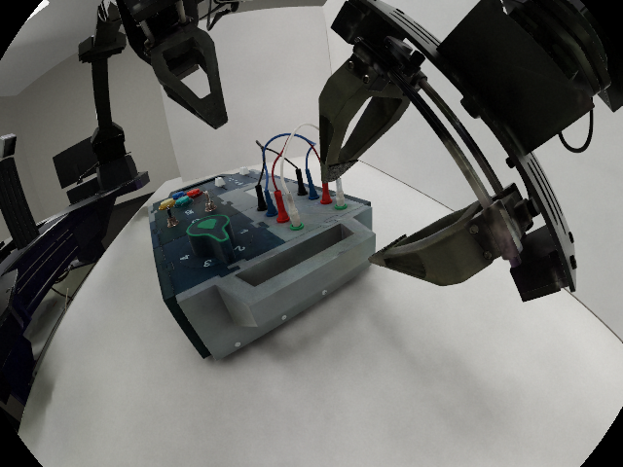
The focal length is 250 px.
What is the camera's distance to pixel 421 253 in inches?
3.77

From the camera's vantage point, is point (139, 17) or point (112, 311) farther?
point (112, 311)

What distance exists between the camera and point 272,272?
193mm

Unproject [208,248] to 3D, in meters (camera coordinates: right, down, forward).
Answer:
(-0.087, 0.013, 0.195)

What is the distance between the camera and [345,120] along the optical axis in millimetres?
109

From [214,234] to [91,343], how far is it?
242 millimetres

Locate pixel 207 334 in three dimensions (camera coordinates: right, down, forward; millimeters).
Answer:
(-82, 80, 172)

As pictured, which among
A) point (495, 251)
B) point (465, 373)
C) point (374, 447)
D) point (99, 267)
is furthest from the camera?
point (99, 267)

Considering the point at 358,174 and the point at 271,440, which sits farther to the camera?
the point at 358,174

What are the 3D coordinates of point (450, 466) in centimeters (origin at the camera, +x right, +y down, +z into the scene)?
(8.9, 15.0, 8.8)

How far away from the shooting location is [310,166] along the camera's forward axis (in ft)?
2.489

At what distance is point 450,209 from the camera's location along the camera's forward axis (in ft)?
1.297

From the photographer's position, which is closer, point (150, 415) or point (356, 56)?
point (356, 56)

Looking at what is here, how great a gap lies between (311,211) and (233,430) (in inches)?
8.44

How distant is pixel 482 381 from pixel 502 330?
0.063 meters

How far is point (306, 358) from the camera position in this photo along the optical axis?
19.0cm

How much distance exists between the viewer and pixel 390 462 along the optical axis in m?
0.103

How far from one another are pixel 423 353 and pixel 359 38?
0.222 metres

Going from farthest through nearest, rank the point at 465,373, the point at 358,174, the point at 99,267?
the point at 358,174 → the point at 99,267 → the point at 465,373

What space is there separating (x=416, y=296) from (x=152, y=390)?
27.6 cm

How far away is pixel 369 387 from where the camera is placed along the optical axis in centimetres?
15.8

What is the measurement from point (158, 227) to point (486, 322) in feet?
1.280

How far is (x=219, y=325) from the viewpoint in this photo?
177 mm
